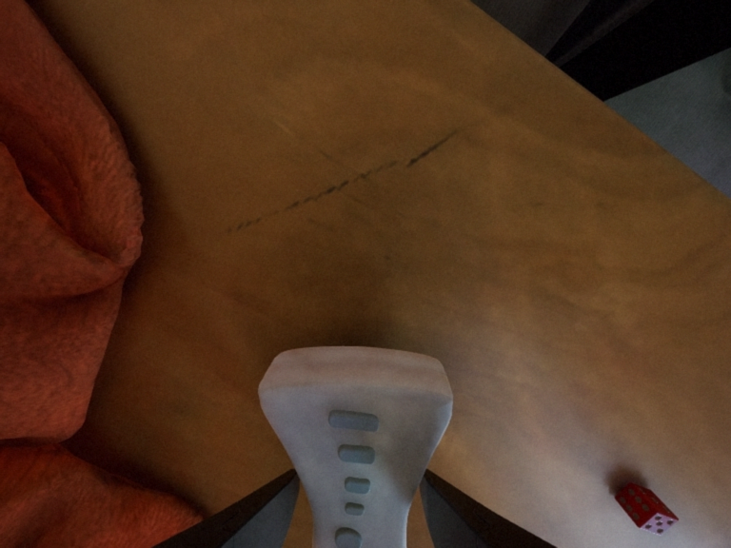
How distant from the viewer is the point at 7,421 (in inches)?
3.76

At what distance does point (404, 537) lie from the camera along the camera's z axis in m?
0.100

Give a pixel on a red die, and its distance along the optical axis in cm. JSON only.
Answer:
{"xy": [643, 510], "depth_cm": 13.1}

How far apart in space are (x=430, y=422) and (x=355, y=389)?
2.8cm

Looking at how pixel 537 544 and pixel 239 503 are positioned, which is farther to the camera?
pixel 239 503

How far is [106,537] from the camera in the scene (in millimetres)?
118

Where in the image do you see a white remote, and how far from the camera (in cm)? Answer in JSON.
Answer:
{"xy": [357, 484], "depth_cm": 8.7}

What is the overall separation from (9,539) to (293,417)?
0.142 m

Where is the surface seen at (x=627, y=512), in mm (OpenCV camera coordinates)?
(148, 135, 136)

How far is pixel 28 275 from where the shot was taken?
72 millimetres

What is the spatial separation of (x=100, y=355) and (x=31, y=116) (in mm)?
97

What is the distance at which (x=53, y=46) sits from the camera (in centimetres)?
8.0

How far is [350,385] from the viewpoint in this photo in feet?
0.260

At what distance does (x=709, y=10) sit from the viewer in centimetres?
26.8

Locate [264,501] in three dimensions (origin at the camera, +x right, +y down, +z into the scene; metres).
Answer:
(-0.035, 0.078, 0.083)

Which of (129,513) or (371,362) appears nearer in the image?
(371,362)

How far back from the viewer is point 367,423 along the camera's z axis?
0.079 metres

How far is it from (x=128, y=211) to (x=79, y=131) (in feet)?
0.106
